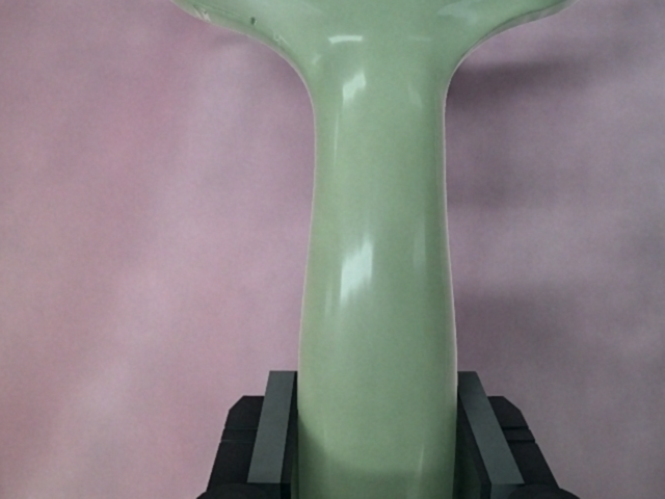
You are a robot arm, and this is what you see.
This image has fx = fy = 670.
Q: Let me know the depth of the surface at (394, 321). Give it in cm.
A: 10.9 centimeters, roughly.
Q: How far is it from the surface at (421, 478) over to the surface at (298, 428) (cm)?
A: About 2.3 centimeters.
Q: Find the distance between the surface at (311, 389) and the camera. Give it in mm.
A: About 114 millimeters from the camera.
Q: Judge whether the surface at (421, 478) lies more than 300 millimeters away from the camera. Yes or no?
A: No
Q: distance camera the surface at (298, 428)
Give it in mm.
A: Maybe 119 millimeters.
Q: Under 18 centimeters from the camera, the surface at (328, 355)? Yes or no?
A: Yes
